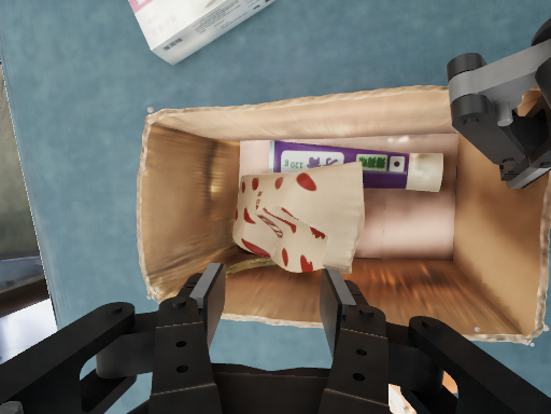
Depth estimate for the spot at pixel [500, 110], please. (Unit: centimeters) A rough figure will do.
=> Maybe 12 centimeters.
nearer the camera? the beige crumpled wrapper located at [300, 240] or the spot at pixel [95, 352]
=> The spot at pixel [95, 352] is the nearer one.
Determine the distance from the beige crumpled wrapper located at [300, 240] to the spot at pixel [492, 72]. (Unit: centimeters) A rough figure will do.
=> My estimate is 17 centimeters.
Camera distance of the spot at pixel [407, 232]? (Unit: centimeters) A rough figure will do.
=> Roughly 33 centimeters.
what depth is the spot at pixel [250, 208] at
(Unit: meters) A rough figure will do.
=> Estimated at 0.29 meters.
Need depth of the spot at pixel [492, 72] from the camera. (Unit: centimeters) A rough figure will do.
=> Estimated at 11 centimeters.
